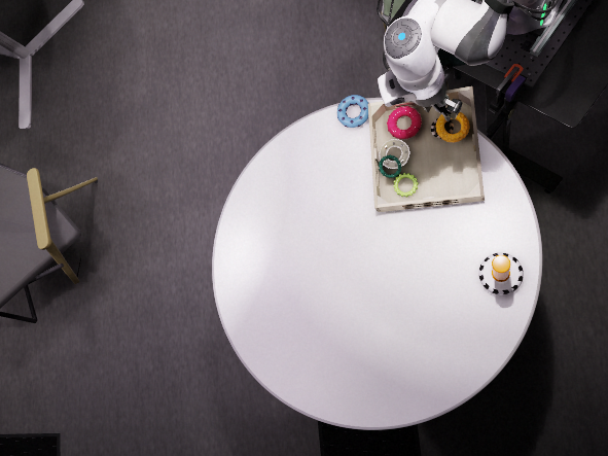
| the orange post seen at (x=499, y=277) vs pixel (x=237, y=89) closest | The orange post seen at (x=499, y=277) |
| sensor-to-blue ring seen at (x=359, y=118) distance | 1.64 meters |
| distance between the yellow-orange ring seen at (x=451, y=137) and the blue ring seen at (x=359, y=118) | 0.26 meters |
